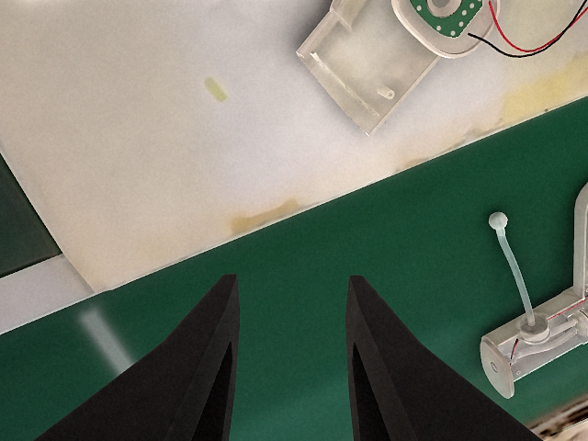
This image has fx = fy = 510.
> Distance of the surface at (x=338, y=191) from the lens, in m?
0.329 metres
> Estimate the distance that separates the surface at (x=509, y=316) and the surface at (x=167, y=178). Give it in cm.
37.2 centimetres
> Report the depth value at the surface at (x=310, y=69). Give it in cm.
28.1 centimetres
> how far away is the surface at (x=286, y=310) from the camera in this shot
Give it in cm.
40.2 centimetres
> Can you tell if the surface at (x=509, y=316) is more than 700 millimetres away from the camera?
no
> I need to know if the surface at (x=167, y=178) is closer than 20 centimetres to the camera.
no
